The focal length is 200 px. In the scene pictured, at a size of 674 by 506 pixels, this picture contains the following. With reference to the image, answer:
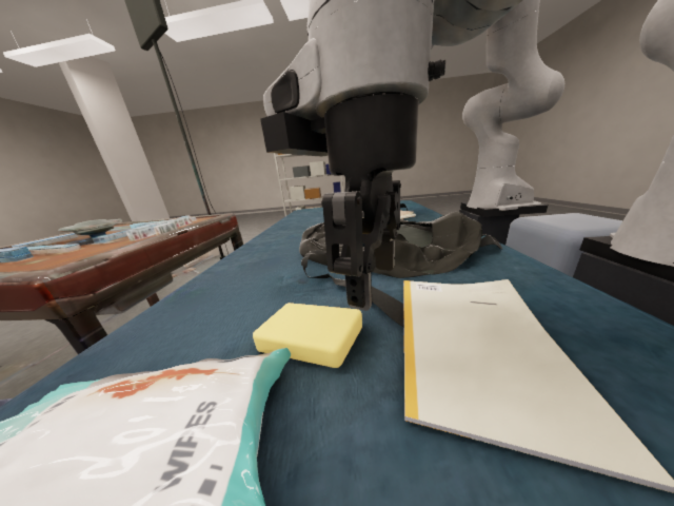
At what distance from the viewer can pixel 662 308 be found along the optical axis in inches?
11.80

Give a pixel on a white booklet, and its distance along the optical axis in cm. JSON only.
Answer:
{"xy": [496, 341], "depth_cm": 21.3}

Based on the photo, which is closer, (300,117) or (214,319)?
(300,117)

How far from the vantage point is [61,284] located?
1.899 ft

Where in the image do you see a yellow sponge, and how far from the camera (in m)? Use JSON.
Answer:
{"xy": [334, 337], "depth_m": 0.214}

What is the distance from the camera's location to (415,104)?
0.476 feet

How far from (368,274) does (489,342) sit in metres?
0.16

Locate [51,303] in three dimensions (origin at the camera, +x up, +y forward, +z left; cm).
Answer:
(-14.0, 56.7, 79.9)

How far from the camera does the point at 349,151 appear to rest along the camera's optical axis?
149 millimetres

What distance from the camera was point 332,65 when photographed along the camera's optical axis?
0.13 metres

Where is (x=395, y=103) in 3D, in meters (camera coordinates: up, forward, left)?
(0.099, 0.135, -0.039)

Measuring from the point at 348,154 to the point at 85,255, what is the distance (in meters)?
1.13

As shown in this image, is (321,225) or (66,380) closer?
(66,380)

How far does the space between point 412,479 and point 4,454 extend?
25.0cm

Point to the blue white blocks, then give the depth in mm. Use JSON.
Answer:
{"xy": [16, 253], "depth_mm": 766}

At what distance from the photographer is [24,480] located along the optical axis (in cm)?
10.4

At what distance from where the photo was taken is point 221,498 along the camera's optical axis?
0.10m

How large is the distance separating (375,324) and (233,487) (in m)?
0.19

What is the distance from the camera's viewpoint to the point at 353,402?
177 mm

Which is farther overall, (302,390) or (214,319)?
(214,319)
